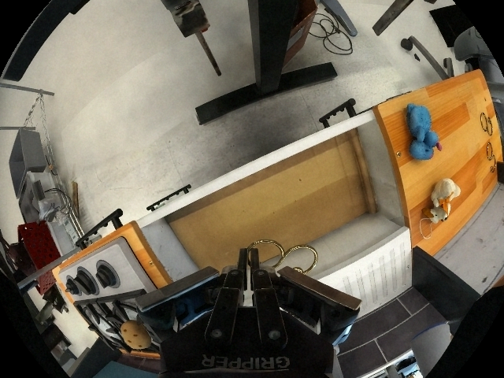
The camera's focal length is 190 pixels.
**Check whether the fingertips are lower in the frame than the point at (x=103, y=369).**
No.

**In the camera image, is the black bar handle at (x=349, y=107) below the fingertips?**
No.

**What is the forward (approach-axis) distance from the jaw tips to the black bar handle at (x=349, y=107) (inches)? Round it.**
Looking down the gripper's axis, the fingertips are behind the black bar handle at (x=349, y=107) by 7 inches.

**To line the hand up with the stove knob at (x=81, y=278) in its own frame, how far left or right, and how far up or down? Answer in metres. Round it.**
In the end effector's frame, pointing the fingers straight at the stove knob at (x=81, y=278) calls for a shift of 0.28 metres left and 0.09 metres down.

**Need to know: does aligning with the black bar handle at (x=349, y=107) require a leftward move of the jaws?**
no

